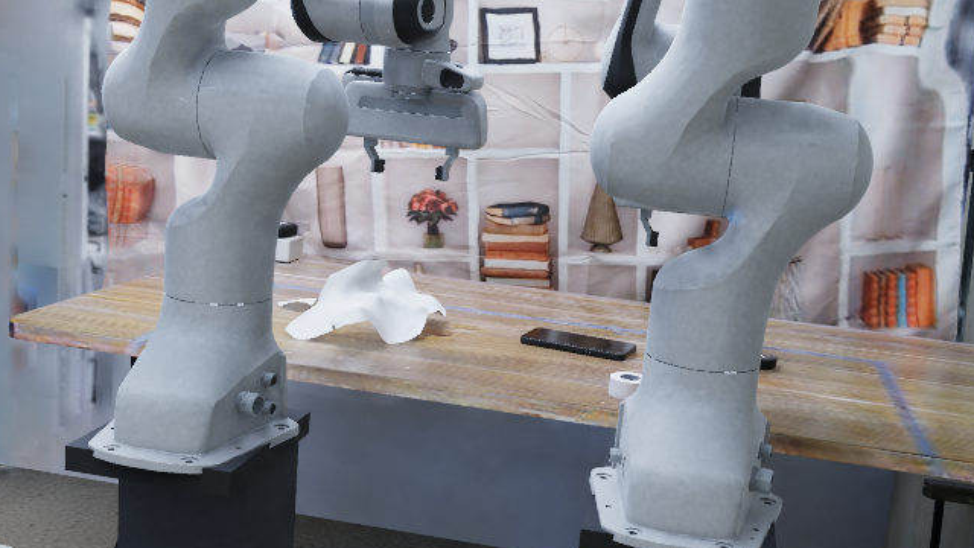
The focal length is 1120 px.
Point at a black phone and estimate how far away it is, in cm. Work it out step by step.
Location: (579, 340)
Opposite edges: (523, 333), (632, 353)
Span in the image = √((632 - 523)² + (353 - 333)²) = 111 px
True span ≈ 17.3 cm
Depth = focal length · true span / span in the image = 1120 · 17.3 / 111 = 174.6 cm
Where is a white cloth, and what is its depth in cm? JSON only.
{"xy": [402, 321], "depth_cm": 170.4}
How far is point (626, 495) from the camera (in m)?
1.011
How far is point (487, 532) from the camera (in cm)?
304.8
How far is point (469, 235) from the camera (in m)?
2.169
